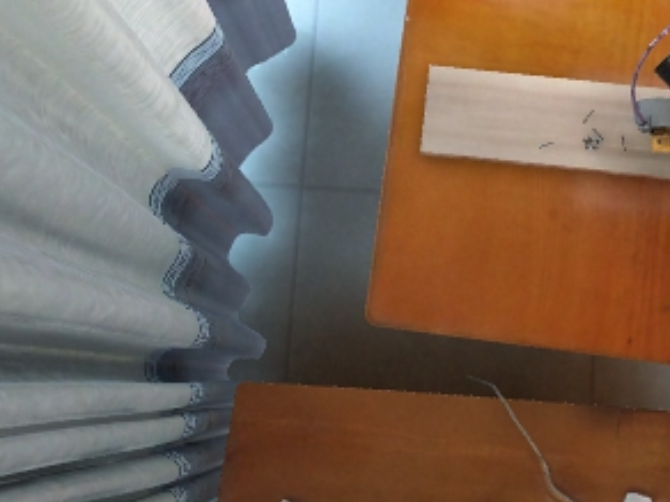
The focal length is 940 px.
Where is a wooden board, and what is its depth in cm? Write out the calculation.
Pixel: (492, 115)
Opposite edges: (567, 167), (576, 80)
Apparent span = √((576 - 567)² + (167 - 80)²) = 87 px
True span ≈ 16.7 cm
Depth = focal length × true span / apparent span = 940 × 16.7 / 87 = 180.4 cm
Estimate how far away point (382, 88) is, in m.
2.601
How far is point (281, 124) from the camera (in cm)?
259.1
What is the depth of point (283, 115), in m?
2.595
